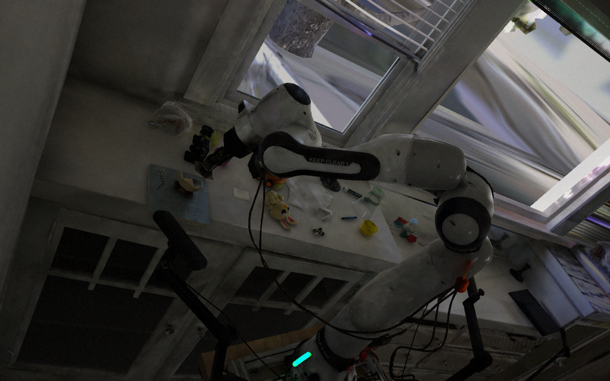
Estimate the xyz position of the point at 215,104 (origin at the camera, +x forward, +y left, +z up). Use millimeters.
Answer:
(1526, 301, 291)

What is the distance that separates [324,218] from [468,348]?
1291 mm

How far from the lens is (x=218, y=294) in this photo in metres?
1.490

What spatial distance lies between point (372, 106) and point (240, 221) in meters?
0.726

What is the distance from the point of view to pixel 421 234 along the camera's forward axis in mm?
2260

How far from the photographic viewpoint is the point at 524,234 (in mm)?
2423

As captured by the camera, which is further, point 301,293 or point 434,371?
point 434,371

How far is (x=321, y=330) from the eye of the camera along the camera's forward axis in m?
1.232

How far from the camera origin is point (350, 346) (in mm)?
1155

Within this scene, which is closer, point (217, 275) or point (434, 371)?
point (217, 275)

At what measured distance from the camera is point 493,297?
7.243ft

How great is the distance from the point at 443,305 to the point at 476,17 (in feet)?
3.768

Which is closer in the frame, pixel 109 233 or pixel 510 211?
pixel 109 233

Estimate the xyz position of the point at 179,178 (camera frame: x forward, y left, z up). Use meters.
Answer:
(1.189, 0.330, 0.031)

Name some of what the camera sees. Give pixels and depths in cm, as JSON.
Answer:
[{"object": "clear plastic bag", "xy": [180, 124], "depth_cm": 135.0}, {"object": "white crumpled sheet", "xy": [299, 193], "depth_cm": 154.4}]

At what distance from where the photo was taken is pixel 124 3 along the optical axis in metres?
1.235

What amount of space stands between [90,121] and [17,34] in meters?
1.121

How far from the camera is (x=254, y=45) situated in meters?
1.436
